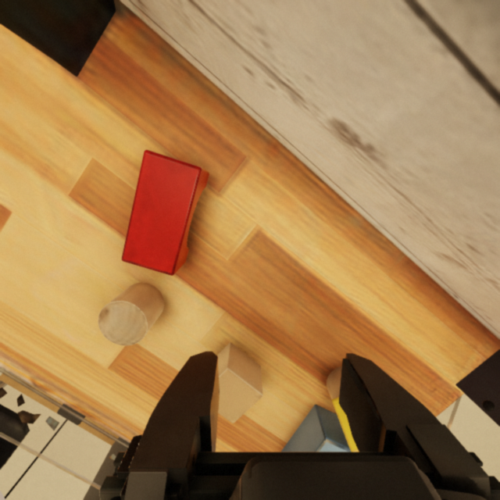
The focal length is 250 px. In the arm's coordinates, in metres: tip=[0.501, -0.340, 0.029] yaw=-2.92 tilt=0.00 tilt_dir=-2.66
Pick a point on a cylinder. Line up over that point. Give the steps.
Cylinder: at (139, 306)
Spot straight below the gripper: (268, 305)
Error right in the image ≈ -0.075 m
Error up in the image ≈ 0.013 m
Image right, in the arm's axes = (cos(yaw), sin(yaw)) = (cos(-2.92), sin(-2.92)) = (-0.976, -0.220)
Image up, in the arm's axes = (-sin(yaw), cos(yaw)) = (0.220, -0.976)
Move = error right × image right + error up × image up = -0.075 × (-0.976, -0.220) + 0.013 × (0.220, -0.976) = (0.076, 0.004) m
Goal = tip + move = (0.501, -0.340) + (0.076, 0.004) = (0.577, -0.336) m
Length of the move = √(0.076² + 0.004²) = 0.076 m
Lined up before moving (within 0.02 m)? 0.076 ≥ 0.02, so no
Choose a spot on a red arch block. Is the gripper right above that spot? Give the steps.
Red arch block: at (170, 201)
Spot straight below the gripper: (268, 305)
Error right in the image ≈ -0.054 m
Error up in the image ≈ 0.072 m
Image right, in the arm's axes = (cos(yaw), sin(yaw)) = (cos(-2.92), sin(-2.92)) = (-0.976, -0.220)
Image up, in the arm's axes = (-sin(yaw), cos(yaw)) = (0.220, -0.976)
Move = error right × image right + error up × image up = -0.054 × (-0.976, -0.220) + 0.072 × (0.220, -0.976) = (0.069, -0.058) m
Goal = tip + move = (0.501, -0.340) + (0.069, -0.058) = (0.570, -0.398) m
Length of the move = √(0.069² + (-0.058)²) = 0.090 m
Lined up (within 0.02 m)? 0.090 ≥ 0.02, so no
